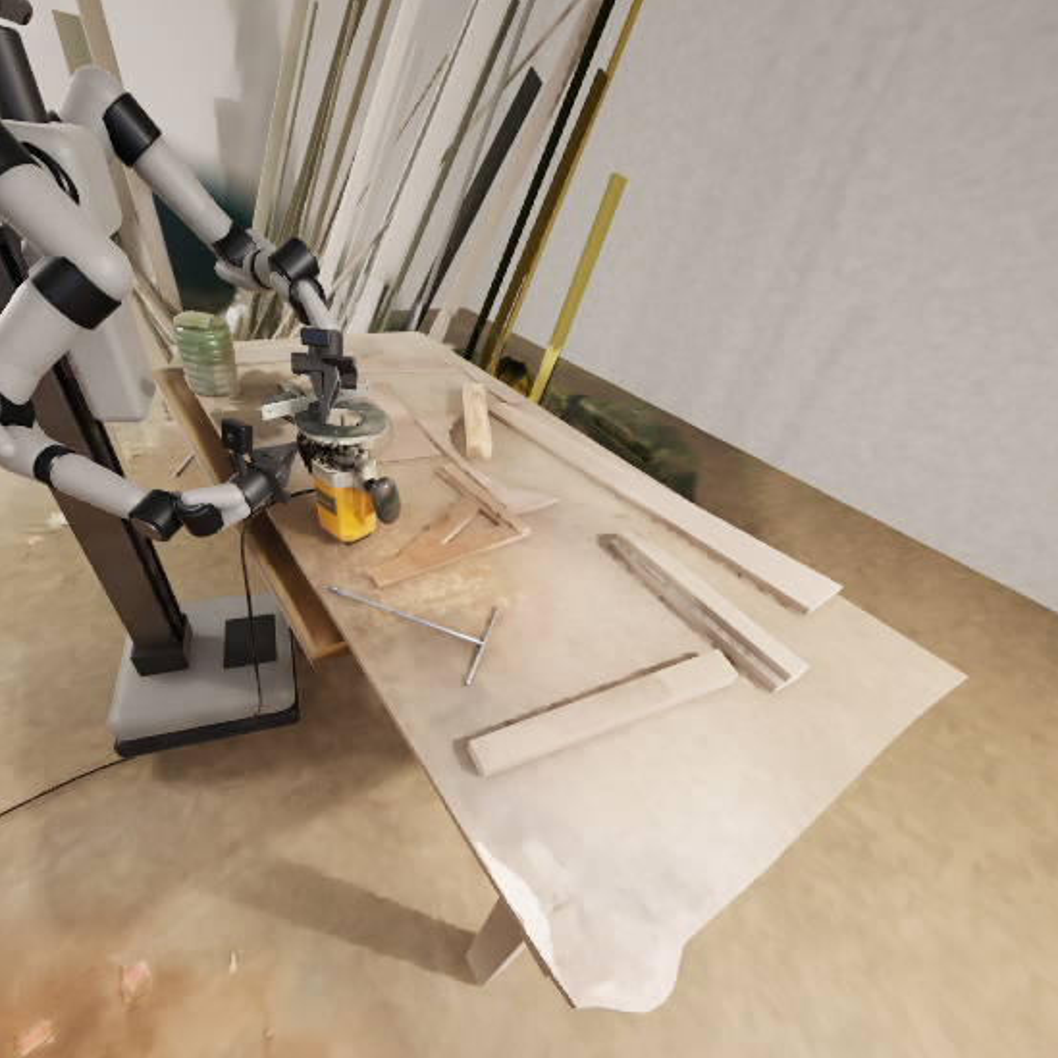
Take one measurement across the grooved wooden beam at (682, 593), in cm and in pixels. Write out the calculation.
Real size ≈ 42.6 cm
Opposite edges: (615, 539), (793, 682)
Apparent size = √((793 - 615)² + (682 - 539)²) = 228 px
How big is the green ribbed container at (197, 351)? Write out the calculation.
Real size ≈ 24.2 cm
Opposite edges: (198, 312), (215, 398)
Apparent size = √((215 - 198)² + (398 - 312)²) = 88 px
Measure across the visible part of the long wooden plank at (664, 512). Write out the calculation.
Real size ≈ 95.9 cm
Opposite edges: (501, 423), (824, 601)
Apparent size = √((824 - 501)² + (601 - 423)²) = 369 px
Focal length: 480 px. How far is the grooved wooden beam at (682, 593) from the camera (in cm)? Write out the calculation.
Distance from the camera = focal length · real size / apparent size = 480 · 42.6 / 228 = 89.7 cm
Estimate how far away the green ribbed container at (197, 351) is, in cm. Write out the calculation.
Distance from the camera = focal length · real size / apparent size = 480 · 24.2 / 88 = 132.0 cm
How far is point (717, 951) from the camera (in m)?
1.210
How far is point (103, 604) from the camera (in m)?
1.809
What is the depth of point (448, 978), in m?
1.113
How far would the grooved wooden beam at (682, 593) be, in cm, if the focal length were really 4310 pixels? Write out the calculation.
Distance from the camera = focal length · real size / apparent size = 4310 · 42.6 / 228 = 805.3 cm
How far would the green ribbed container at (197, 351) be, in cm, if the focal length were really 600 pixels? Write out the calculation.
Distance from the camera = focal length · real size / apparent size = 600 · 24.2 / 88 = 165.0 cm
